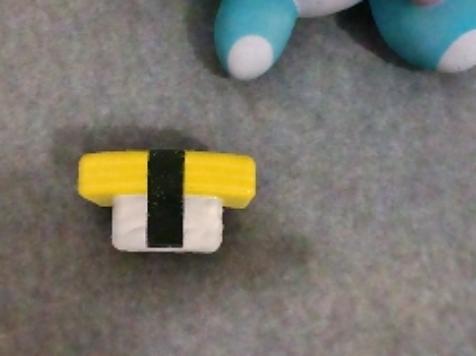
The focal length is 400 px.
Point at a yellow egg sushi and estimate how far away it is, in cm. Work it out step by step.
Location: (187, 217)
Endpoints: (88, 198), (247, 202)
Apparent size = √((247 − 88)² + (202 − 198)²) = 159 px
Physical size ≈ 4.0 cm
Depth = focal length × physical size ÷ apparent size = 400 × 4.0 ÷ 159 = 10.1 cm
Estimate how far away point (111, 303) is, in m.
0.108
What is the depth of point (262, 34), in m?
0.110
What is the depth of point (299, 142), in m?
0.119
